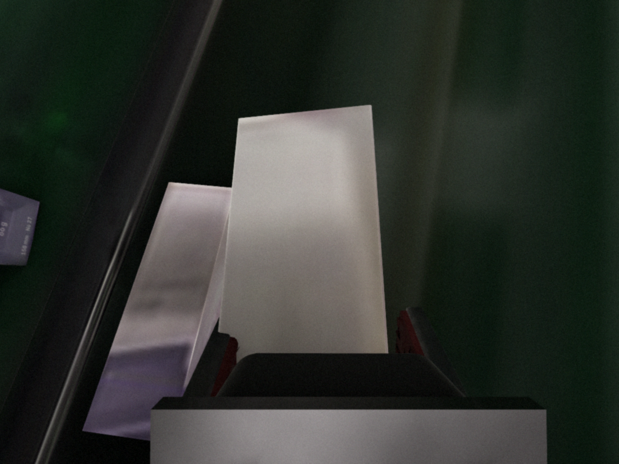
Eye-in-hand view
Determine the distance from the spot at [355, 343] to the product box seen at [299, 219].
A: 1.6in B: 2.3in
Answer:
A: 1.6in
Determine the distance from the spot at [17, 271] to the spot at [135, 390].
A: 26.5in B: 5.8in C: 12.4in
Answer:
B: 5.8in
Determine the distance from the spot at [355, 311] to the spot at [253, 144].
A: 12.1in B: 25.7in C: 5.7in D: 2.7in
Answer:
D: 2.7in
